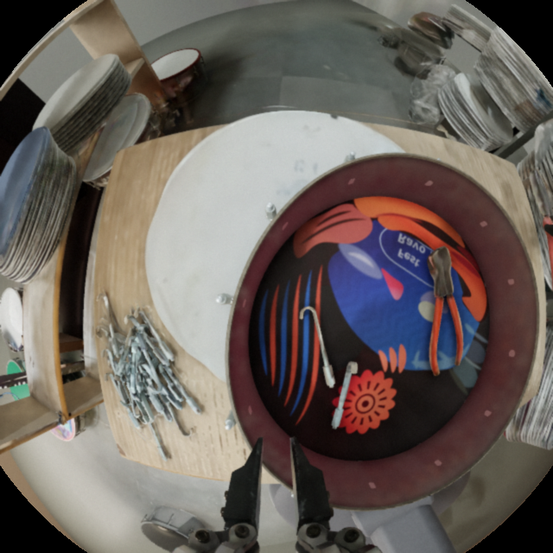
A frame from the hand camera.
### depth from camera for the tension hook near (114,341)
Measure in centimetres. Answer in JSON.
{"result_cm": 21.3}

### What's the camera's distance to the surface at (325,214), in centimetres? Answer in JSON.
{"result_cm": 22.9}

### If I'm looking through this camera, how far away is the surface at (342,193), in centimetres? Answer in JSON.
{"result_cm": 20.7}

